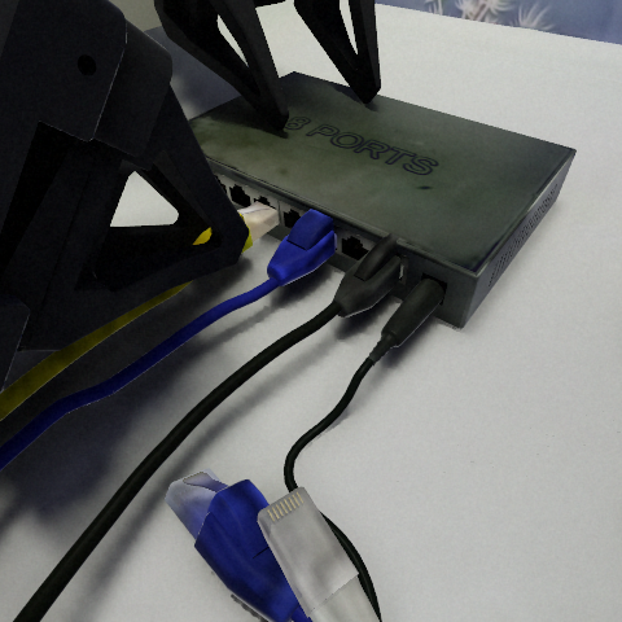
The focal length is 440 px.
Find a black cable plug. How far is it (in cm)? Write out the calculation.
Location: (373, 276)
Opposite edges: (356, 262), (385, 294)
Apparent size = √((385 − 356)² + (294 − 262)²) = 43 px
Actual size ≈ 1.4 cm
Distance = focal length × actual size / apparent size = 440 × 1.4 / 43 = 14.3 cm
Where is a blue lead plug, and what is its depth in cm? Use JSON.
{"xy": [209, 509], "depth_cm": 9.8}
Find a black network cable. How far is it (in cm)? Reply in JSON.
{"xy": [110, 516], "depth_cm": 9.5}
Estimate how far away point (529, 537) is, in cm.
10.8
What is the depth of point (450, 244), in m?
0.144
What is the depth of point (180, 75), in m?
0.317
